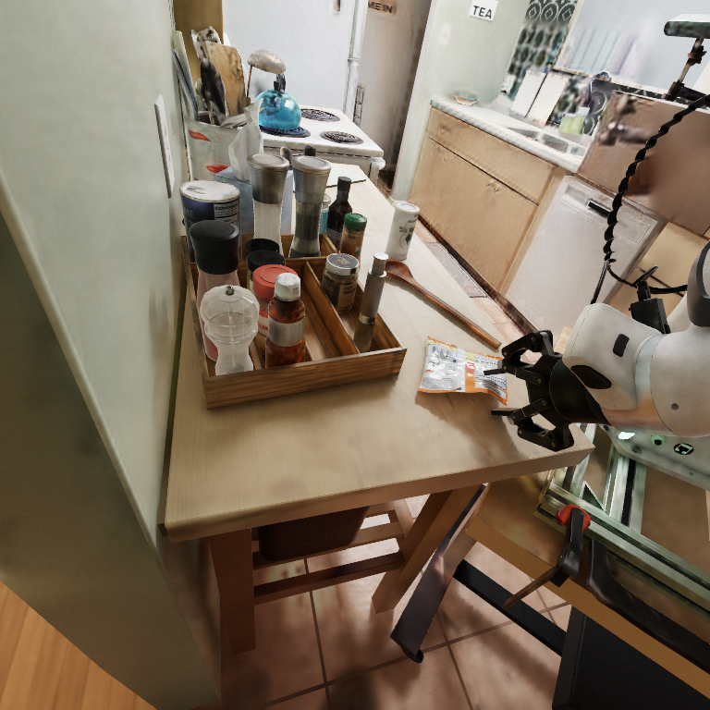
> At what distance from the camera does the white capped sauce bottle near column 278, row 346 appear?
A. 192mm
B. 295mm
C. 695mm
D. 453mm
D
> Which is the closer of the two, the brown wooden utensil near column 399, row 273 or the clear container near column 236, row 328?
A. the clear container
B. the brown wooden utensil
A
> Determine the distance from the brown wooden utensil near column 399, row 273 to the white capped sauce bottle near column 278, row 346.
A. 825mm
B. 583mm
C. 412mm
C
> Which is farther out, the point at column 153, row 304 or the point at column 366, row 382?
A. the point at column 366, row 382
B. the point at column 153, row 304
A
